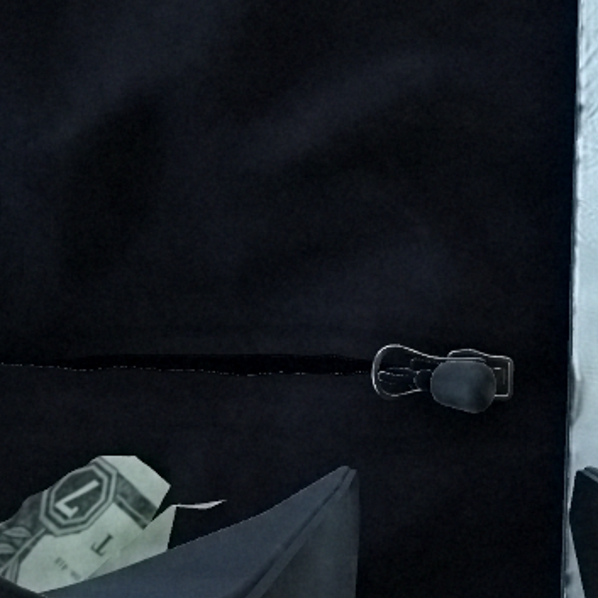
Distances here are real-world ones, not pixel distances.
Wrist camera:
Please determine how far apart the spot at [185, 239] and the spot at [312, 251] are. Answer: Roughly 1.1 in.
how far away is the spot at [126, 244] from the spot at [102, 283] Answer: Roughly 0.4 in.
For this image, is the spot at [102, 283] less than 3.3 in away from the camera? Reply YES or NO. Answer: NO.
